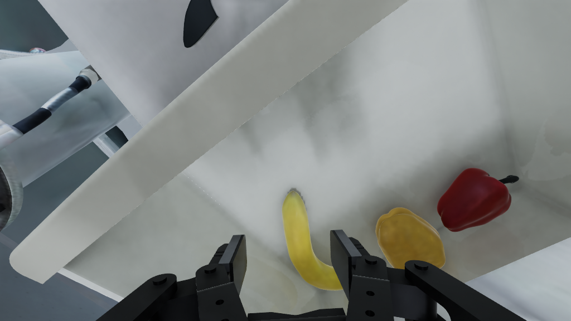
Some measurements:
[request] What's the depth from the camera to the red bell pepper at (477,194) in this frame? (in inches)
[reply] about 10.6 in
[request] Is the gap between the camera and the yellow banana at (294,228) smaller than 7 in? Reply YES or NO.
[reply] NO
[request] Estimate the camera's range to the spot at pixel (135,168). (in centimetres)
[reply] about 11.2 cm
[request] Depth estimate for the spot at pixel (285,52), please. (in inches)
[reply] about 3.7 in
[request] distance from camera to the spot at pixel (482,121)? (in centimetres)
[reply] about 27.8 cm
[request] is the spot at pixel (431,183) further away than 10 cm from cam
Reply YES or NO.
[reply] YES
